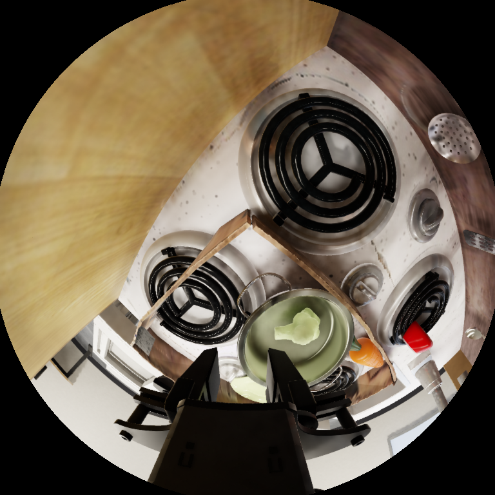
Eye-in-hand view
<question>left/right + up/down from the tool axis to the light green broccoli at x=310, y=331</question>
<answer>Right 1.9 inches and up 0.6 inches</answer>
<question>how far do my fingers have to go to hit the point at x=410, y=251, each way</question>
<answer>Right 6.2 inches, up 2.9 inches and forward 0.9 inches</answer>
<question>Determine if the end effector, advanced 0.5 inches along its pointing direction, would still be short of the point at x=385, y=254. Answer yes or no.</question>
<answer>Yes</answer>
<question>the 3d offset from hand to the point at x=358, y=381 in hand frame</question>
<answer>Right 6.6 inches, down 4.8 inches and forward 3.2 inches</answer>
<question>In the wrist view, how should the gripper be shifted to sit in line with the point at x=385, y=254?</question>
<answer>Right 4.8 inches and up 2.8 inches</answer>
<question>How far ahead of the fingertips is the light green broccoli at x=310, y=331, measured along the gripper's pointing direction?</question>
<answer>Approx. 0.8 inches</answer>
